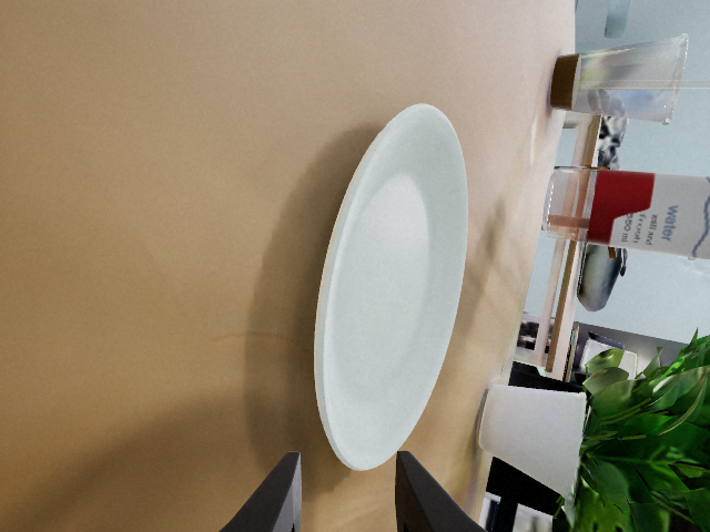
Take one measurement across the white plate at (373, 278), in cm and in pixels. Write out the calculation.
Actual size ≈ 14.3 cm
Edge pixels: (354, 469), (427, 104)
Size in pixels = √((427 − 354)² + (469 − 104)²) = 372 px
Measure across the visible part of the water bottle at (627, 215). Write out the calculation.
Actual size ≈ 6.1 cm
Edge pixels: (625, 248), (630, 170)
Size in pixels = √((630 − 625)² + (248 − 170)²) = 78 px
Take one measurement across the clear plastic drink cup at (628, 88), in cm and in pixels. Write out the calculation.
Actual size ≈ 8.1 cm
Edge pixels: (621, 45), (634, 119)
Size in pixels = √((634 − 621)² + (119 − 45)²) = 75 px
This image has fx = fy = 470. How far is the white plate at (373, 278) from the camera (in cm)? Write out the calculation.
Distance from the camera = focal length × actual size / size in pixels = 470 × 14.3 / 372 = 18.1 cm
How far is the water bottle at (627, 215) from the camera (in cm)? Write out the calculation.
Distance from the camera = focal length × actual size / size in pixels = 470 × 6.1 / 78 = 36.8 cm
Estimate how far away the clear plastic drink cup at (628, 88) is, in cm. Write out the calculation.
Distance from the camera = focal length × actual size / size in pixels = 470 × 8.1 / 75 = 50.8 cm
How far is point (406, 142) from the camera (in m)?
0.185
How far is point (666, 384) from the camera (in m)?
0.413
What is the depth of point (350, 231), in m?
0.166
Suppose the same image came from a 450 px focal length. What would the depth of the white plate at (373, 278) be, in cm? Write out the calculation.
Distance from the camera = focal length × actual size / size in pixels = 450 × 14.3 / 372 = 17.3 cm
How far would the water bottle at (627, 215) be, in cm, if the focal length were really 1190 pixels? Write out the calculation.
Distance from the camera = focal length × actual size / size in pixels = 1190 × 6.1 / 78 = 93.1 cm
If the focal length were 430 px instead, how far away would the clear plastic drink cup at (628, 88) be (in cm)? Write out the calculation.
Distance from the camera = focal length × actual size / size in pixels = 430 × 8.1 / 75 = 46.4 cm
